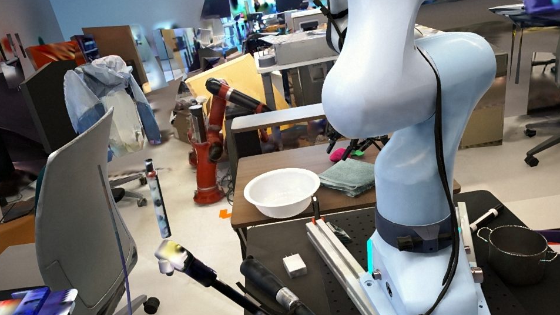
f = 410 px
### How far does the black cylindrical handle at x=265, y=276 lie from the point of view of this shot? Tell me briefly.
In this image, the depth of the black cylindrical handle at x=265, y=276 is roughly 798 millimetres.

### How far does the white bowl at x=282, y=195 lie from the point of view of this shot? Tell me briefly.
In this image, the depth of the white bowl at x=282, y=195 is roughly 1204 millimetres.

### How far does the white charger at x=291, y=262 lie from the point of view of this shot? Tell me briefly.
In this image, the depth of the white charger at x=291, y=262 is roughly 853 millimetres.

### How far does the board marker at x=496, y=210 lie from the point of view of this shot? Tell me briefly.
In this image, the depth of the board marker at x=496, y=210 is roughly 912 millimetres.

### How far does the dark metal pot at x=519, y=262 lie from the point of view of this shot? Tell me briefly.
In this image, the depth of the dark metal pot at x=519, y=262 is roughly 708 millimetres.

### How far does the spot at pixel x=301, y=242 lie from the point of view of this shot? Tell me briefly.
In this image, the depth of the spot at pixel x=301, y=242 is roughly 945 millimetres.

